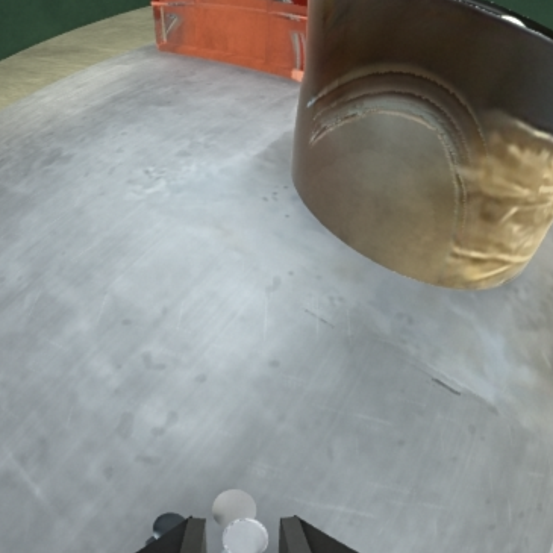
Getting the TCP in line with the cylindrical container at pixel (x=423, y=103) takes 8.5 cm right and 18.2 cm up.
To line the gripper up with the small white cylinder at pixel (x=252, y=544), it needs to move 0.4 cm right.
The hand-frame displacement from the fingertips to the surface at (x=452, y=228) is 11.8 cm right, 13.4 cm up and 5.5 cm forward.
In my own camera frame, to point at the surface at (x=534, y=235) I have to go up.
